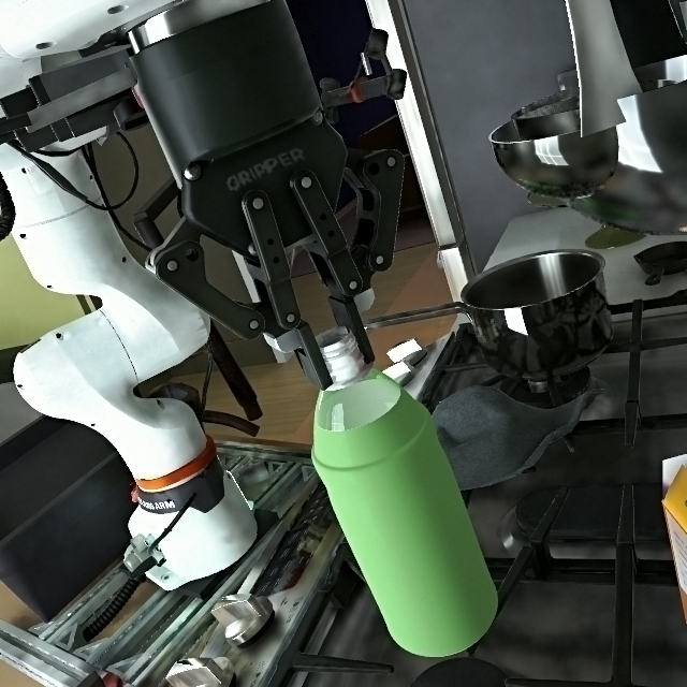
Prompt: Tell me which of the small black pan at (x=676, y=256) and the green soap bottle at (x=417, y=510) is more distant from the lens.
Response: The small black pan.

Prompt: Along the viewing direction, how far away is the grey kitchen towel at (x=481, y=457)?
Response: ~65.6 centimetres.

Prompt: Is the surface at (x=492, y=234) at a shallower depth than the steel pot at (x=510, y=309)?
Response: No.

Prompt: Would you say the surface at (x=295, y=216) lies more than 70 centimetres from where the camera is?
Response: No.

Prompt: Can you tell me whether the surface at (x=495, y=393) or the surface at (x=654, y=538) is closer to the camera?
Response: The surface at (x=654, y=538).

Prompt: Tell me the distance from the viewpoint to the surface at (x=497, y=257).
Response: ~140.9 centimetres.

Prompt: In the actual world, the grey kitchen towel at (x=481, y=457) is how far from the steel pot at (x=510, y=309)?
Response: ~19.2 centimetres.

Prompt: Give me the depth of the surface at (x=532, y=608).
Response: ~60.5 centimetres.

